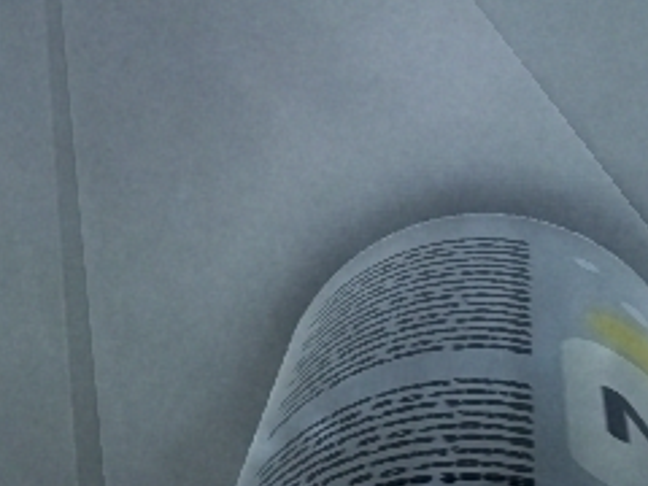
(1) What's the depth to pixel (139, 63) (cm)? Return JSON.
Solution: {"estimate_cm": 25.9}
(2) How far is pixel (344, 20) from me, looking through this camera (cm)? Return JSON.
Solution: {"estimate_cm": 25.4}
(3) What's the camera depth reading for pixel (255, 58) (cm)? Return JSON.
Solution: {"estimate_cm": 25.7}
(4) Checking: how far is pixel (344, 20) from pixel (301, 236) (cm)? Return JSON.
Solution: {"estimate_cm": 3.5}
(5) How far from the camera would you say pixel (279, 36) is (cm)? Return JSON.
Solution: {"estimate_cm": 25.6}
